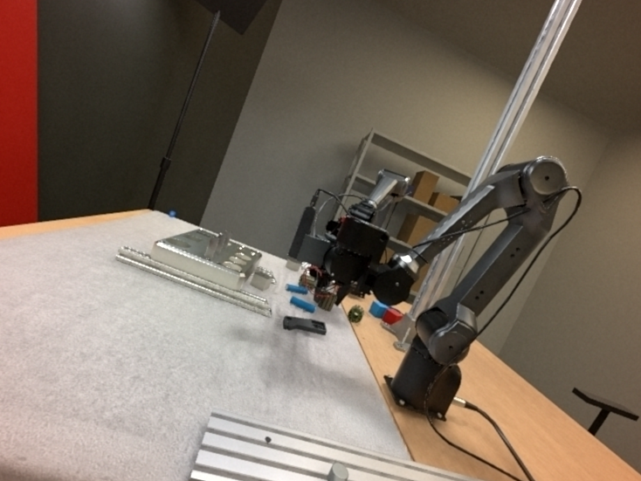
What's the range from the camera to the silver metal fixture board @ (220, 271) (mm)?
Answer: 614 mm.
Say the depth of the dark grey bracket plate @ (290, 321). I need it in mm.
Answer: 618 mm.
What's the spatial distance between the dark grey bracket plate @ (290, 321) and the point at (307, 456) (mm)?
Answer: 313 mm.
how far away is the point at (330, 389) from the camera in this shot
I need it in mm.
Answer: 469 mm.
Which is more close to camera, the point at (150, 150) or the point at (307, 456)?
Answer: The point at (307, 456).
